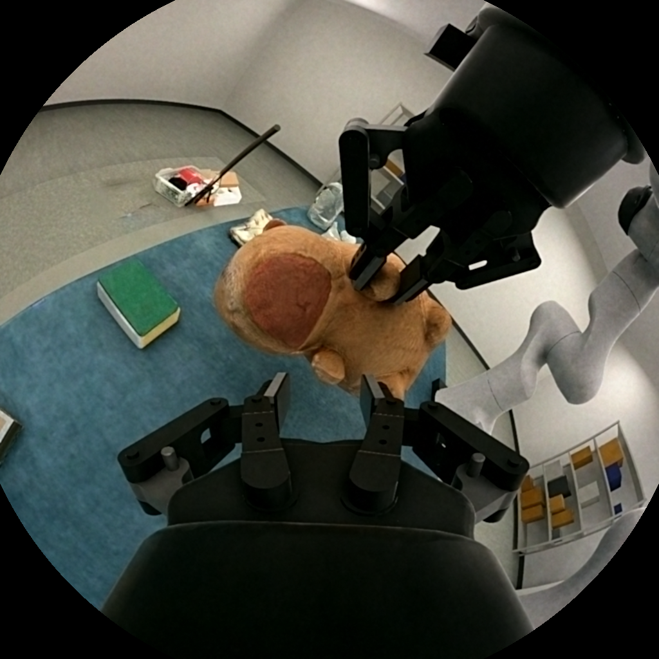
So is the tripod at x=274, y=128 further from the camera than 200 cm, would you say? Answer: nope
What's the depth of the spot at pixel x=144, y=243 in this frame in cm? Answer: around 109.1 cm
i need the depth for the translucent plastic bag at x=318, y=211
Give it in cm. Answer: around 68.6 cm
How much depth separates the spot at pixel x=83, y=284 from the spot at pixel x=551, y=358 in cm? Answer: around 16.0 cm
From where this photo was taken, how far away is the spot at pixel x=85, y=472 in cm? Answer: around 12.8 cm
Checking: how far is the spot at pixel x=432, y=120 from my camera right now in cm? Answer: around 6.7 cm
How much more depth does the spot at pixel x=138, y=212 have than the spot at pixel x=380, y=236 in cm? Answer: around 102.2 cm
